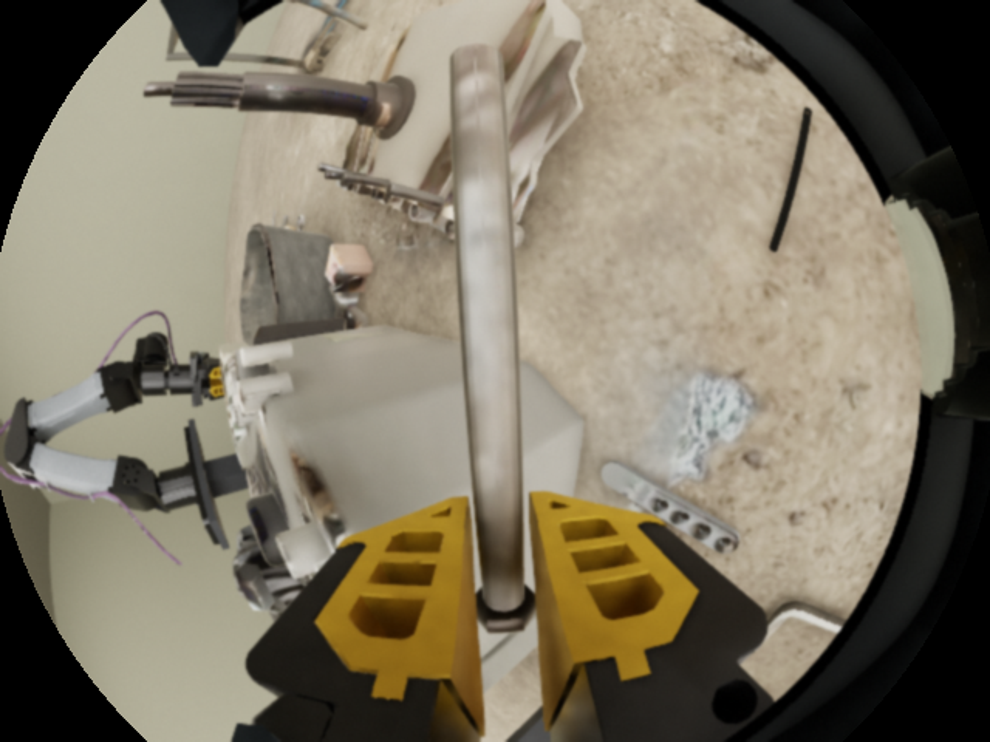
Lateral offset direction of the grey holed bar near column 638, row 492 relative to the TCP: left or right? Reply in plain English.
Answer:
Right!
in the cam frame, jaws up or down toward the thin black strip
Reply in plain English.
Answer:
Go up.
how much to nudge the hand left or right for the thin black strip
Reply in plain English.
Answer:
Estimate: 218 mm right.
If the gripper moves 60 mm in the direction it points, is it still short of the thin black strip, or not? Answer yes or no.
Answer:
yes
